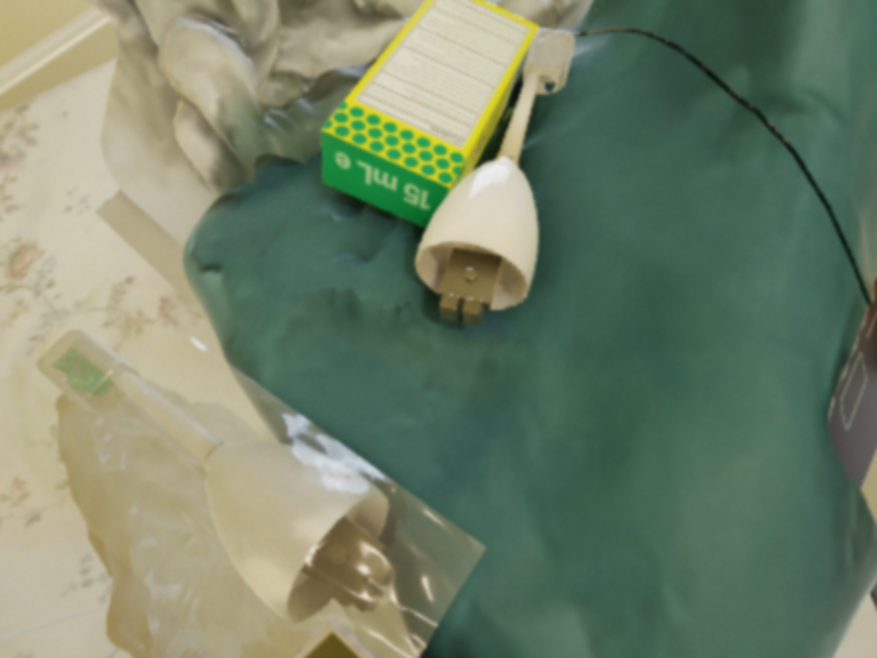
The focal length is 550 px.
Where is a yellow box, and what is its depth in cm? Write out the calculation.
Position in the image: (459, 93)
Opposite edges: (367, 72), (491, 134)
Span in the image = sqrt((491 - 367)**2 + (134 - 72)**2) = 139 px
Actual span ~ 4.9 cm
Depth = focal length * actual span / span in the image = 550 * 4.9 / 139 = 19.4 cm
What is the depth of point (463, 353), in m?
0.18
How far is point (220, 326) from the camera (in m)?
0.19
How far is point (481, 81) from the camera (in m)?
0.20
